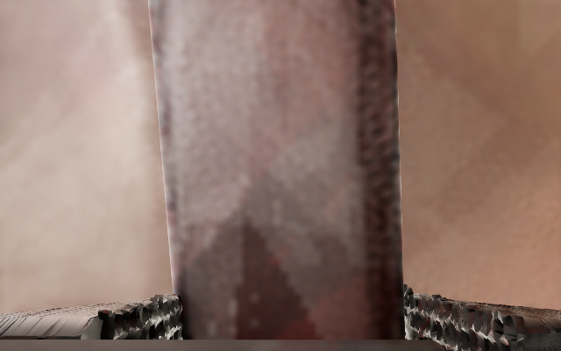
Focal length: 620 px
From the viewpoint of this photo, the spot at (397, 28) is 22.4 cm away.
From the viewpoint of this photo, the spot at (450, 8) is 22.3 cm away.
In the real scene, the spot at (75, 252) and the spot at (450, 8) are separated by 16.9 cm, point to point.
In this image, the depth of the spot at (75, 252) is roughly 24.3 cm.
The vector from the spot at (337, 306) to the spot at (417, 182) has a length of 11.0 cm.
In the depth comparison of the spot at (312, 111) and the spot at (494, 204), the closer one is the spot at (312, 111).
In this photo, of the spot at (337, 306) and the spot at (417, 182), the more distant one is the spot at (417, 182).
